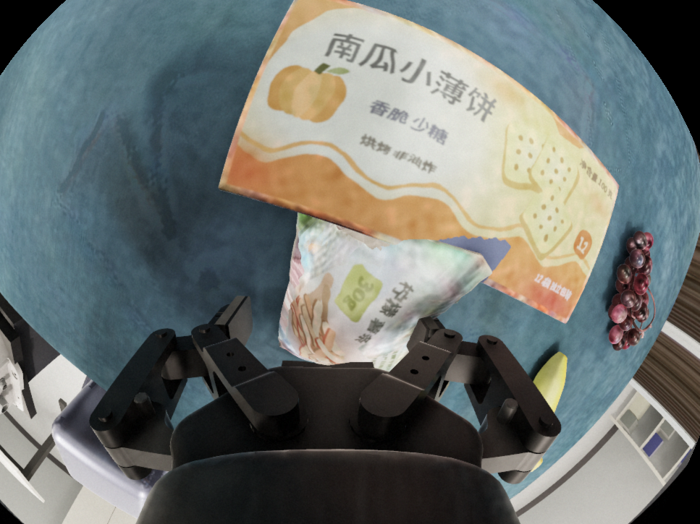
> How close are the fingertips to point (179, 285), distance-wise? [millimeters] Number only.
98
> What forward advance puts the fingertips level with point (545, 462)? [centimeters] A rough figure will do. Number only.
1
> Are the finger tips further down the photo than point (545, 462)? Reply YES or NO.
NO
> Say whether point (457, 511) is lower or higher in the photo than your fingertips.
lower
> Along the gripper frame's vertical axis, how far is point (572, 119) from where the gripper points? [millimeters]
up by 144
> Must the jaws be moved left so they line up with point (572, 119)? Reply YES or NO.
NO
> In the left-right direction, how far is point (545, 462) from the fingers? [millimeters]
right by 331
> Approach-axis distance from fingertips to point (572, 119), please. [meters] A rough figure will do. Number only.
0.01
